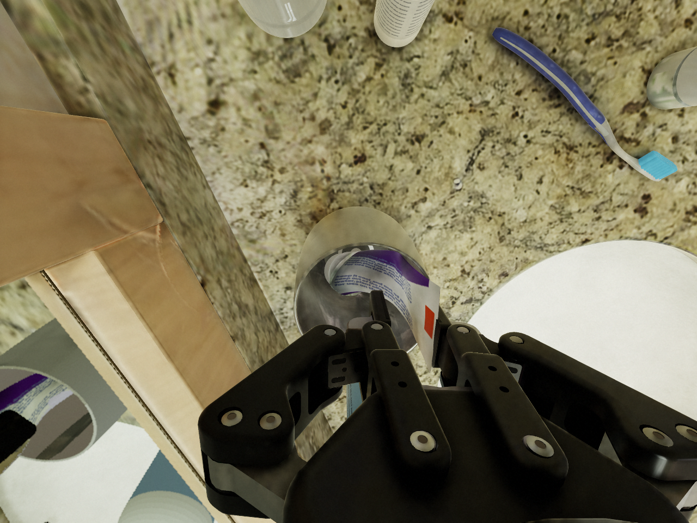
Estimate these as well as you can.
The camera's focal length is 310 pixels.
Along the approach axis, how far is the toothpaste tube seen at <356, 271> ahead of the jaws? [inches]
1.9 in
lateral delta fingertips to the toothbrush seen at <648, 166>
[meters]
Right by 0.209 m
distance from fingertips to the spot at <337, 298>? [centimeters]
9.7 cm
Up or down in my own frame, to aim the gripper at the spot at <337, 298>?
Down
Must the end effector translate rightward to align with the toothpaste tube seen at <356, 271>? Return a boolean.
False
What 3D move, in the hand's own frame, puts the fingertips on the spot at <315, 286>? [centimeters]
Left by 5.5 cm, down by 1.9 cm, forward by 7.6 cm
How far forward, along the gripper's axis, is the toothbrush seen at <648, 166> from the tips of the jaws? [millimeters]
99 mm
